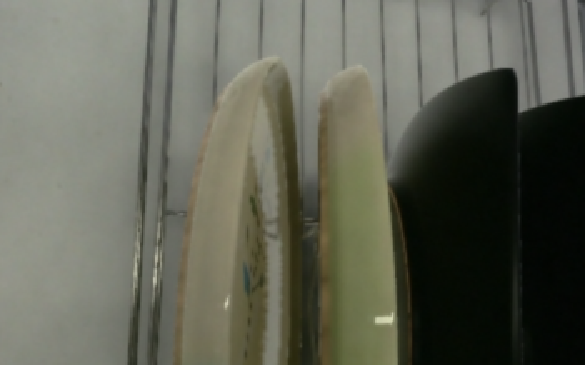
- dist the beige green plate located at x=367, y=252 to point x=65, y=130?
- 24.8 cm
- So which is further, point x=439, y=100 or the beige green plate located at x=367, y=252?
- Point x=439, y=100
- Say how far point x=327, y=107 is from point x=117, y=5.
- 23.3 cm
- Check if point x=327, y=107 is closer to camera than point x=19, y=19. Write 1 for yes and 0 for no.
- 1
